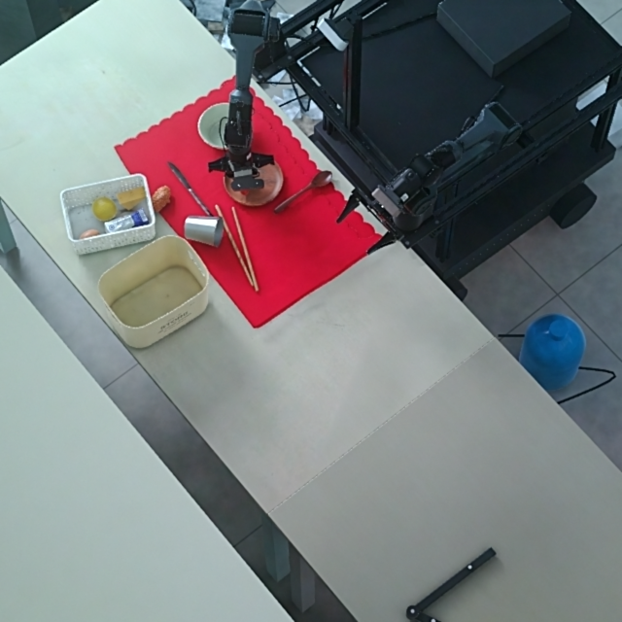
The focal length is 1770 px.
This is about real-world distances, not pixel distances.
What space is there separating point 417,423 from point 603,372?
1.043m

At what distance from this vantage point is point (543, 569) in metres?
4.037

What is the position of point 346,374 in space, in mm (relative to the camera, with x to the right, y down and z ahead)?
(85, 152, 4241)

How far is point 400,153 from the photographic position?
177.00 inches

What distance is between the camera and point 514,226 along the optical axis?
499.6 cm

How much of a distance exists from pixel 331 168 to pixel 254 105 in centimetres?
27.1

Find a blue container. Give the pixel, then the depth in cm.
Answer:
(556, 344), 483.8 cm

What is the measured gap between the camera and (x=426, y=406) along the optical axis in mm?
4200

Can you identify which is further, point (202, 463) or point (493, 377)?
point (202, 463)

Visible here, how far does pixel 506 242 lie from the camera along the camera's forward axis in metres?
5.129

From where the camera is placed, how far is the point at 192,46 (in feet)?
15.158

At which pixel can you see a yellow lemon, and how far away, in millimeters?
(103,210), 4363 millimeters

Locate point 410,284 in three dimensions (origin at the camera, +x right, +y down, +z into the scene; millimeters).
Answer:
(244, -65, 4337)

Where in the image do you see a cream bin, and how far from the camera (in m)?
(160, 301), 4.319 m

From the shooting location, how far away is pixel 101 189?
4379mm

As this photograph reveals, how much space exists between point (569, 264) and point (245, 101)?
140.6cm

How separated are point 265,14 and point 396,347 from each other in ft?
2.794

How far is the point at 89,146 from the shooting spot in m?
4.501

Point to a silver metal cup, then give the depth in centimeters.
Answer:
(215, 229), 438.7 centimeters

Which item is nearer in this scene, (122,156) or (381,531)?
(381,531)

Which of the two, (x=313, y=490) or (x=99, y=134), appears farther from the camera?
(x=99, y=134)
